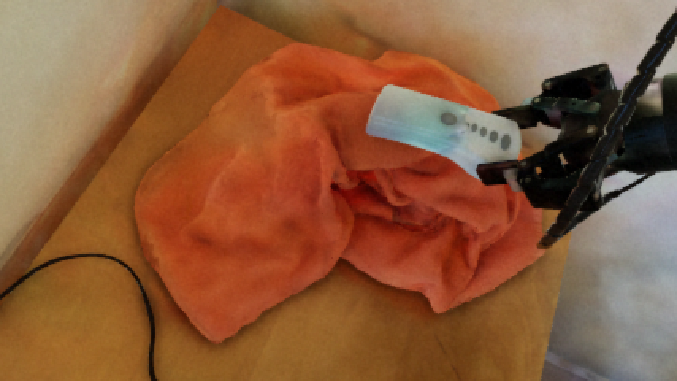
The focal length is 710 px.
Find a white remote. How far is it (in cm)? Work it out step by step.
Location: (392, 118)
Opposite edges: (438, 153), (454, 103)
Apparent span = √((454 − 438)² + (153 − 103)²) = 52 px
True span ≈ 4.6 cm
Depth = focal length × true span ÷ apparent span = 710 × 4.6 ÷ 52 = 62.8 cm
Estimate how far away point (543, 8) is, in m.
0.77
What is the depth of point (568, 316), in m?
1.27
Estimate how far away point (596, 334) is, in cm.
128.8
